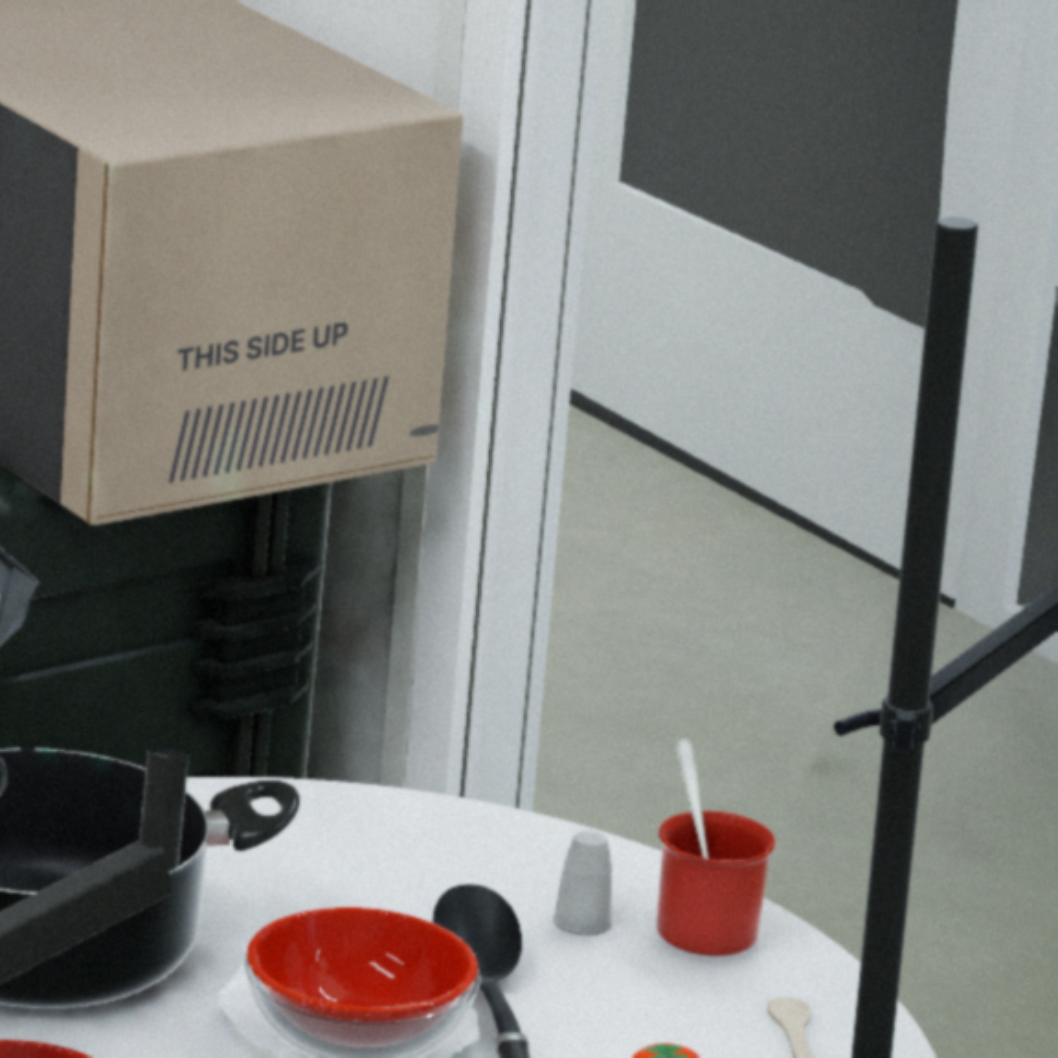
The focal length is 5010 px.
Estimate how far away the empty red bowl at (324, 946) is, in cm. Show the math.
Physical span ≈ 16.4 cm
Edges: (248, 964), (477, 964)
Apparent span = 477 - 248 = 229 px
Distance = focal length · physical span / apparent span = 5010 · 16.4 / 229 = 358.8 cm
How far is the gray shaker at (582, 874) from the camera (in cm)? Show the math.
Physical span ≈ 7.8 cm
Edges: (582, 832), (582, 934)
Apparent span = 934 - 832 = 102 px
Distance = focal length · physical span / apparent span = 5010 · 7.8 / 102 = 383.1 cm
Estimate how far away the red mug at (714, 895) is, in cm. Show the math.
Physical span ≈ 11.4 cm
Edges: (713, 956), (716, 812)
Apparent span = √((716 - 713)² + (956 - 812)²) = 144 px
Distance = focal length · physical span / apparent span = 5010 · 11.4 / 144 = 396.6 cm
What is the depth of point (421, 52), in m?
4.118
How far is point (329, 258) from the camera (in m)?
3.957
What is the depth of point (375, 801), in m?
3.963
